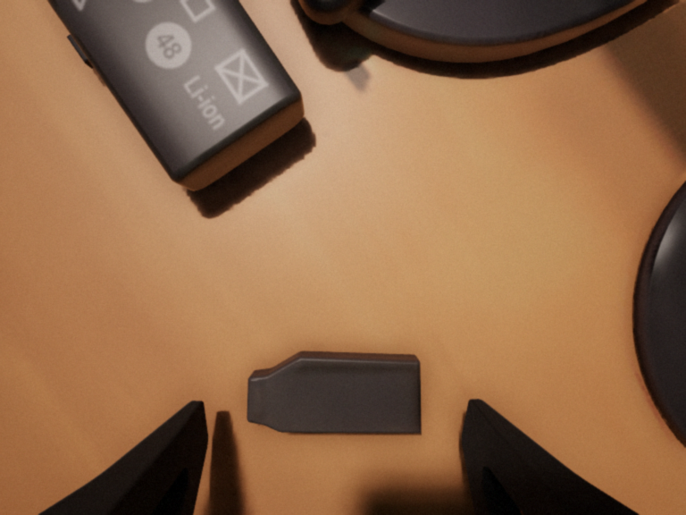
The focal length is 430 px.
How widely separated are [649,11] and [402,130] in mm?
80

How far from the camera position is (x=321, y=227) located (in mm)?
122

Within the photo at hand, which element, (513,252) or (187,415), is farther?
(513,252)

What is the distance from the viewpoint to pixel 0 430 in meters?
0.12

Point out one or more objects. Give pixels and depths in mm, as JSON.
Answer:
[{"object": "laptop battery", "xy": [230, 86], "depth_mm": 100}, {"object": "small plastic adapter", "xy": [376, 397], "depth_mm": 115}]

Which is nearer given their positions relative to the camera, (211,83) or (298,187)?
(211,83)

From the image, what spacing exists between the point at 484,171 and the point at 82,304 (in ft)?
0.39

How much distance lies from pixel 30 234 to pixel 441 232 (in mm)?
115

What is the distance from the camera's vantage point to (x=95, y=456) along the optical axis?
0.12 m

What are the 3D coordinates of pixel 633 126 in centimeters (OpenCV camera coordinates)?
(8.4, -3.8, 12.4)

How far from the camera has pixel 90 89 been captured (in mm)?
119

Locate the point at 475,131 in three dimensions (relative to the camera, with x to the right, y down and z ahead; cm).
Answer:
(3.8, -3.6, 12.3)

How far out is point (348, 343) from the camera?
0.12m

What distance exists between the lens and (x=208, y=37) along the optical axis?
100 millimetres

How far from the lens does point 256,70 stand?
0.330ft

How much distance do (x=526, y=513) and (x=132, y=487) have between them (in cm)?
6.7

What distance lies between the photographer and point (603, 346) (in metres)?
0.12
